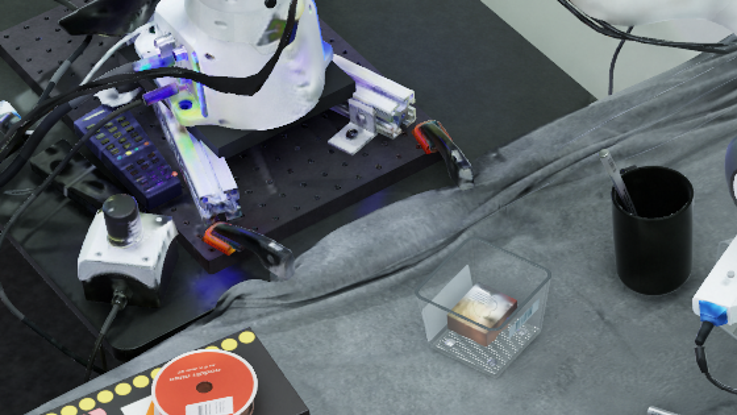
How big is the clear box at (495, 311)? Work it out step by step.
Real span ≈ 12.6 cm
Endpoints: (426, 278), (539, 332)
Span in pixels = √((539 − 426)² + (332 − 278)²) = 125 px
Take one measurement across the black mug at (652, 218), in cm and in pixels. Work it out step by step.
Real span ≈ 12.8 cm
Endpoints: (652, 166), (652, 296)
Span in pixels = 296 − 166 = 130 px
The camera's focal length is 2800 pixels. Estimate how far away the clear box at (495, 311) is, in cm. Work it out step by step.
Depth = focal length × real span ÷ span in pixels = 2800 × 12.6 ÷ 125 = 282.2 cm
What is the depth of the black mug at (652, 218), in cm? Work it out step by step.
Depth = focal length × real span ÷ span in pixels = 2800 × 12.8 ÷ 130 = 275.7 cm
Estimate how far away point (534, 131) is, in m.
2.96
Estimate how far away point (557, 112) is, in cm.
300.2
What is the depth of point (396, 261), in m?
2.84
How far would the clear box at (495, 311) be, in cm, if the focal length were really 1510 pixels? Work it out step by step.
Depth = focal length × real span ÷ span in pixels = 1510 × 12.6 ÷ 125 = 152.2 cm
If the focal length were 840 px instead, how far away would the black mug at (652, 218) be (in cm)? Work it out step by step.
Depth = focal length × real span ÷ span in pixels = 840 × 12.8 ÷ 130 = 82.7 cm
